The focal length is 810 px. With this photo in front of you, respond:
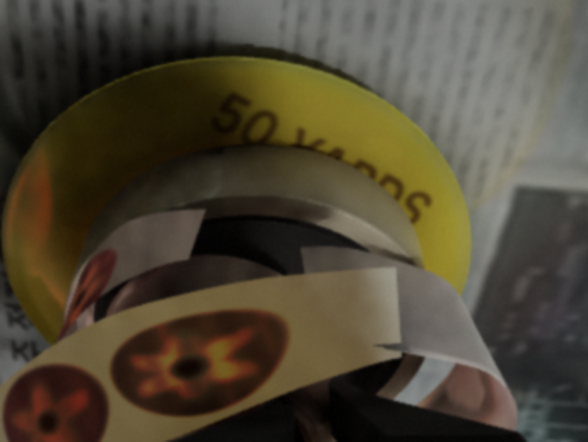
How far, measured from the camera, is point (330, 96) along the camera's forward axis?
0.587 ft

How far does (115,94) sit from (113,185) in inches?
0.99

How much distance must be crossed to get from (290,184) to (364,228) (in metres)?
0.018

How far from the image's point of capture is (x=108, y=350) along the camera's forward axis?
0.455ft

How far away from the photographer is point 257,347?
0.140m

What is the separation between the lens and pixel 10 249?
0.205 metres

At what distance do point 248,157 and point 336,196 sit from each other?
0.86 inches

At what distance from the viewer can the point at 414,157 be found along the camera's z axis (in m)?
0.190

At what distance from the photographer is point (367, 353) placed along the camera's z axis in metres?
0.144

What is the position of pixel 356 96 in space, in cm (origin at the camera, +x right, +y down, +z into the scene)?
(1.4, -2.8, 17.9)

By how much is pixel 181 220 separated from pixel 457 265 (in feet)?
0.270

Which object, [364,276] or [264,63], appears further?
[264,63]

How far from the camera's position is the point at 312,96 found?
0.179 meters

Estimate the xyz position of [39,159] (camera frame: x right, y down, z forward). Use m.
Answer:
(-0.060, -0.015, 0.188)

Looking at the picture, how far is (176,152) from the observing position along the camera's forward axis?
0.187m

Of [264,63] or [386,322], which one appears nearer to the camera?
[386,322]

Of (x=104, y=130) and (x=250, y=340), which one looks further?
(x=104, y=130)

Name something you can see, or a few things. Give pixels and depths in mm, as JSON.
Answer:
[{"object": "sticker roll", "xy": [185, 362], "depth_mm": 138}]
